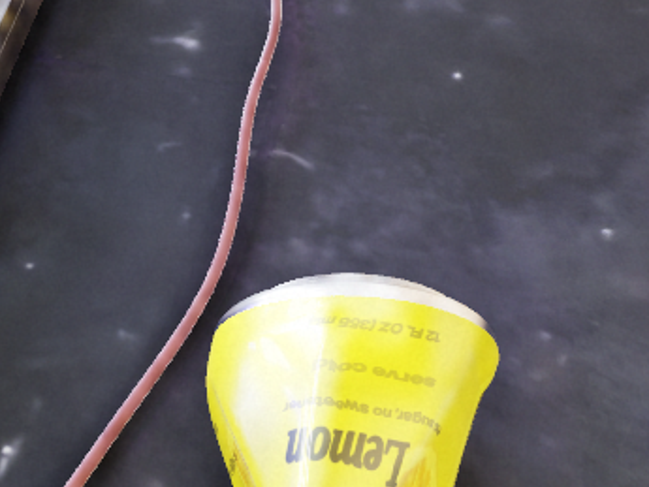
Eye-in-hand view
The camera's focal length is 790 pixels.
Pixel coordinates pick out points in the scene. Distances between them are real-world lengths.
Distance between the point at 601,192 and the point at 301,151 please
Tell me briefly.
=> Looks like 102 mm.
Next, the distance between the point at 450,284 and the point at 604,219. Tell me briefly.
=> Approximately 61 mm.
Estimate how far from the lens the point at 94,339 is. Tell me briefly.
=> 226 mm, roughly.
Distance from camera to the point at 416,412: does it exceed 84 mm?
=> Yes
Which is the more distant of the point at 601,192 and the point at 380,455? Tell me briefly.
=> It would be the point at 601,192.
